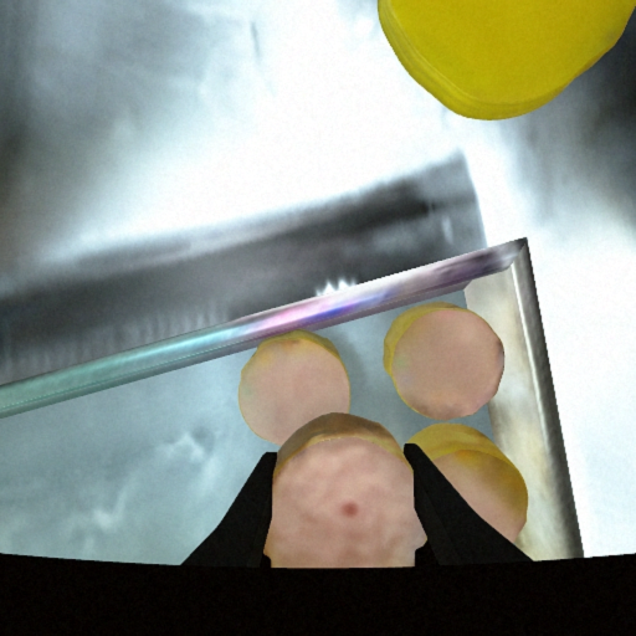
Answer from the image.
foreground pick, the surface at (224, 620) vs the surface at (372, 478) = The surface at (224, 620)
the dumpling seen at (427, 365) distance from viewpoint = 16 centimetres
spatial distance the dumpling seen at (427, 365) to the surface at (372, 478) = 6 centimetres
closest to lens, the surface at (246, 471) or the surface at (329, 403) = The surface at (329, 403)
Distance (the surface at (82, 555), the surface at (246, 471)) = 7 centimetres
